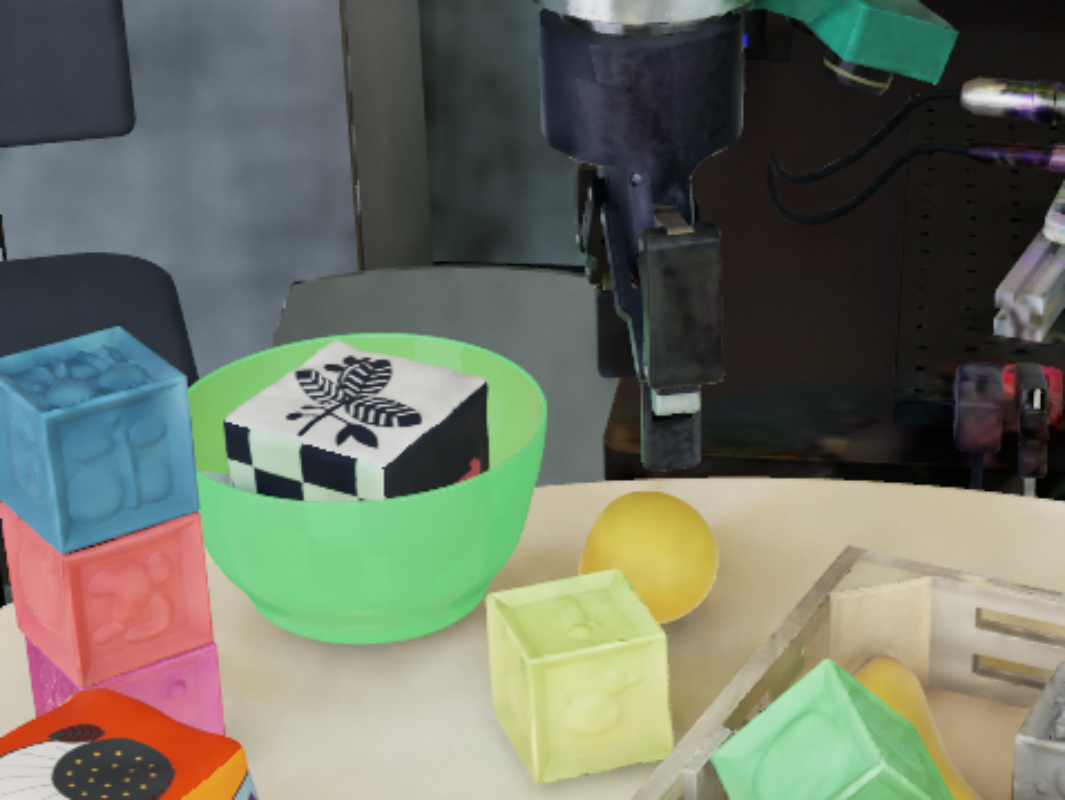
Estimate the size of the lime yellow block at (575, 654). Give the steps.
Real size ≈ 7.4 cm
Opposite edges: (560, 578), (599, 770)
Size in pixels = √((599 - 560)² + (770 - 578)²) = 196 px
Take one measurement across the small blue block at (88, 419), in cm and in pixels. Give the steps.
Real size ≈ 7.5 cm
Opposite edges: (67, 339), (119, 536)
Size in pixels = √((119 - 67)² + (536 - 339)²) = 204 px
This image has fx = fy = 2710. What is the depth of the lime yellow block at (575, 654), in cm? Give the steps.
Depth = focal length × real size / size in pixels = 2710 × 7.4 / 196 = 102.3 cm
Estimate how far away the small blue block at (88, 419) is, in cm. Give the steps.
Depth = focal length × real size / size in pixels = 2710 × 7.5 / 204 = 99.6 cm
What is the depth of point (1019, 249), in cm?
150.6
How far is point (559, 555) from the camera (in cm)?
115.3
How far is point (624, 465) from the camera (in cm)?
132.1
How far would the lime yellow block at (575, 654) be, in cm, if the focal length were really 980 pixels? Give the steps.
Depth = focal length × real size / size in pixels = 980 × 7.4 / 196 = 37.0 cm
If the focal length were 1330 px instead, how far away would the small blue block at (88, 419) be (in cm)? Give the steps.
Depth = focal length × real size / size in pixels = 1330 × 7.5 / 204 = 48.9 cm
